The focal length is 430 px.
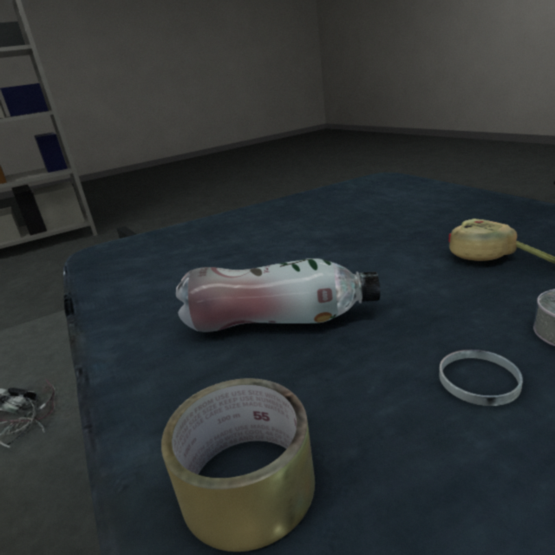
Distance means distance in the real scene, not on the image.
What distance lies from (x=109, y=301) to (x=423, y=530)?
1.523 ft

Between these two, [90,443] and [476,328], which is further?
[476,328]

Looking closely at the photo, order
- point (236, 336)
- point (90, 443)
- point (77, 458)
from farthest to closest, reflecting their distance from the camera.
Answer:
point (77, 458) → point (236, 336) → point (90, 443)

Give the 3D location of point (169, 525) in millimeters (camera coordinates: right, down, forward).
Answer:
(-68, 156, 273)

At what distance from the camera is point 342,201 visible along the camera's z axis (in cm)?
84.8

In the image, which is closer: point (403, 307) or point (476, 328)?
point (476, 328)

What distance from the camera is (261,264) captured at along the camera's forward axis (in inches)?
24.49

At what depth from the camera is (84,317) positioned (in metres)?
0.545

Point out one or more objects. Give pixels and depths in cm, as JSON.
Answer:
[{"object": "yellow tape measure", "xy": [489, 247], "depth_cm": 51.1}]

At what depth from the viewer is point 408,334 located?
42.4 cm

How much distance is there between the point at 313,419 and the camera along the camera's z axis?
0.339 metres

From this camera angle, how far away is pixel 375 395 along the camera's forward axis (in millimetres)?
354

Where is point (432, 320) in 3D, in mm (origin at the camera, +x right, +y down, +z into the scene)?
(157, 43, 440)

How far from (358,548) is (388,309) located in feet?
0.869

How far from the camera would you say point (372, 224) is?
0.713 m

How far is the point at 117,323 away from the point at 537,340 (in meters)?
0.444

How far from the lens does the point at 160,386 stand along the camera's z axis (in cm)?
40.1

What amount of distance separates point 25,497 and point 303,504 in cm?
133.3
